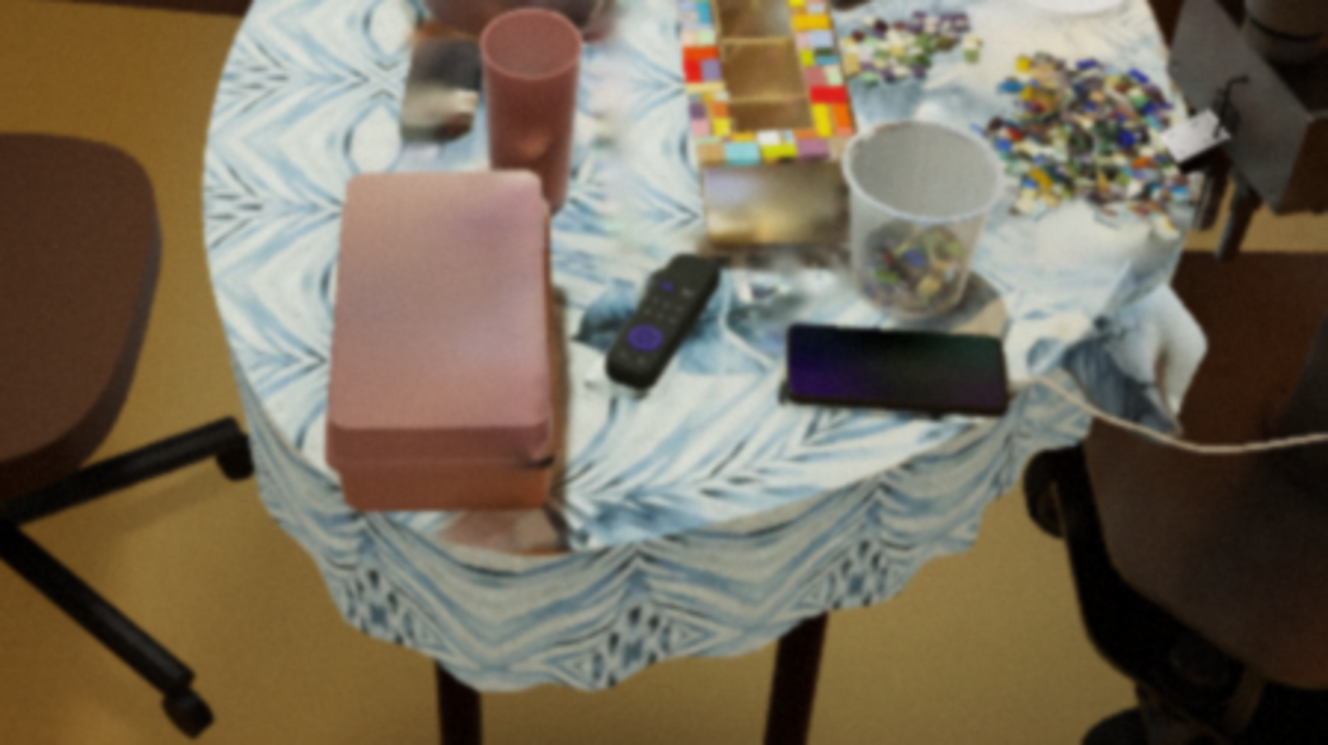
the translucent plastic tub at [915, 196] measured width (centimetres): 10
object width the pink box at [403, 362] (centimetres): 15
the mosaic wooden box at [761, 60] z distance from camera (centimetres): 160
physical length of the translucent plastic tub at [915, 196] (centimetres): 15
sensor-to-black remote control at [666, 311] distance (centimetres): 143
